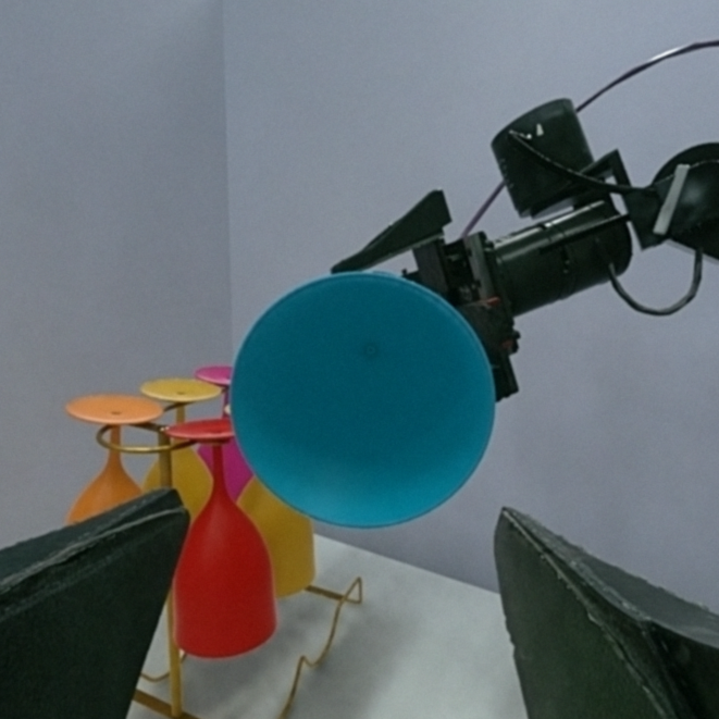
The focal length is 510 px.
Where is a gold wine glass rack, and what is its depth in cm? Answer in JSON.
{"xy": [176, 701], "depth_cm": 47.8}
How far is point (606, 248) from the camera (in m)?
0.345
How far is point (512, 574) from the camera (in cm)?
12.5
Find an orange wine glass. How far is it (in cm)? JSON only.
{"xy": [124, 407], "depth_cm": 44.6}
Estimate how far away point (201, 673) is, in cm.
59.8
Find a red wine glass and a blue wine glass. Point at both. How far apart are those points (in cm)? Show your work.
Red wine glass: pixel (226, 616), depth ≈ 37.5 cm
Blue wine glass: pixel (360, 373), depth ≈ 25.8 cm
Offset across the image ≈ 19.5 cm
Depth offset = 37.5 − 25.8 = 11.7 cm
Distance = √(offset across the image² + depth offset²) = √(19.5² + 11.7²) = 22.7 cm
